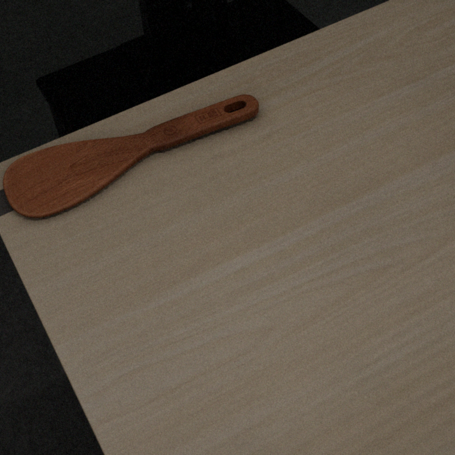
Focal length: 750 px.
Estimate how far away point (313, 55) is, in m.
0.668
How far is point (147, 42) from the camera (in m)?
1.255
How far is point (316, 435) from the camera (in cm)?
43.8
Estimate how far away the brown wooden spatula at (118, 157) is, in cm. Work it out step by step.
Real size: about 21.5 cm
Opposite edges: (5, 195), (258, 111)
Size in pixels = sqrt((258 - 5)^2 + (195 - 111)^2) = 267 px
Distance from the camera = focal length * real size / size in pixels = 750 * 21.5 / 267 = 60.4 cm
